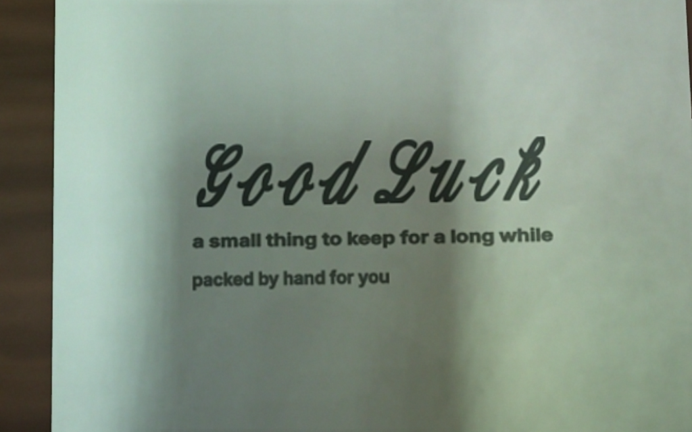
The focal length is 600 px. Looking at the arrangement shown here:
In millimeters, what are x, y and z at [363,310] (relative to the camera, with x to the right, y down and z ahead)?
(2, 11, 71)

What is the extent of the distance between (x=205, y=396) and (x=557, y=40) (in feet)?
0.197

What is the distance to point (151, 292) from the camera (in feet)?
0.236

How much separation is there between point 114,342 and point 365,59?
0.045m

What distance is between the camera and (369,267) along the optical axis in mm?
71

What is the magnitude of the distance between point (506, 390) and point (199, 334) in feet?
0.121

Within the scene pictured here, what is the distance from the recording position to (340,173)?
0.072 m

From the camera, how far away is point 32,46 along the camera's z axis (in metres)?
0.147

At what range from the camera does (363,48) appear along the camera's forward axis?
0.239 ft

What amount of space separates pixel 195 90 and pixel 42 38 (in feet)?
0.318

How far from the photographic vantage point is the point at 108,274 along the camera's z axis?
0.237 ft

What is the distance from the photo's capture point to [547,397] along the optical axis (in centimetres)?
7.0

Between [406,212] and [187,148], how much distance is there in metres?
0.028

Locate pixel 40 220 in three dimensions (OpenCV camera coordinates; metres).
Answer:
(-0.073, 0.001, 0.144)

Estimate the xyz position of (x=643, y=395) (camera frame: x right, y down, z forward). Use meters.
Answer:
(0.035, 0.021, 0.070)

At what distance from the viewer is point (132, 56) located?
74 mm

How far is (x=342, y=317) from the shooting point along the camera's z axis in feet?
0.233

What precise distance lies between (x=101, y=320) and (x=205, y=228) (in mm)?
17
